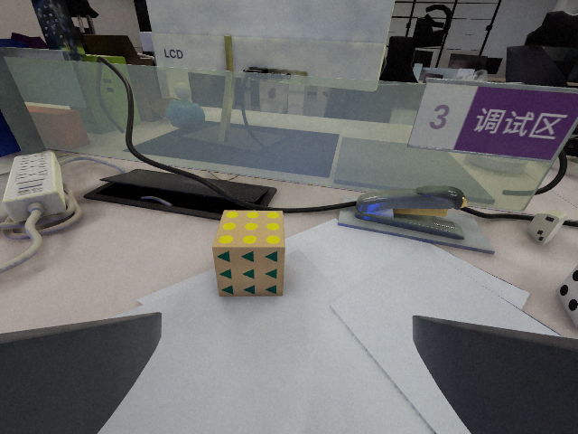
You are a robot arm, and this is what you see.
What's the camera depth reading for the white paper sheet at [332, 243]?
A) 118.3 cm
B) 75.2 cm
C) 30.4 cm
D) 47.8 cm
C) 30.4 cm

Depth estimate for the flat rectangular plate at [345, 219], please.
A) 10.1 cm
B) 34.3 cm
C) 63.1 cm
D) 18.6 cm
B) 34.3 cm

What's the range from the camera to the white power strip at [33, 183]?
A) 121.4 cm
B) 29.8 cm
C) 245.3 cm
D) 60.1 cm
B) 29.8 cm

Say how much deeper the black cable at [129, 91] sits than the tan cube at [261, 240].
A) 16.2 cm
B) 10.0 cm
A) 16.2 cm

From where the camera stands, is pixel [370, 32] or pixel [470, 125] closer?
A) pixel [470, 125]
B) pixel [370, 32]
A) pixel [470, 125]

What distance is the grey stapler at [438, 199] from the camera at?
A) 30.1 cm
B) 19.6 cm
A) 30.1 cm

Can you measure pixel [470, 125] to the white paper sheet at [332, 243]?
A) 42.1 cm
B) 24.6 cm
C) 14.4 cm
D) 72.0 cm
B) 24.6 cm

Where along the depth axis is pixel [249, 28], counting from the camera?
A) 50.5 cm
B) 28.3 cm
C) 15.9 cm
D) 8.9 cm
A) 50.5 cm

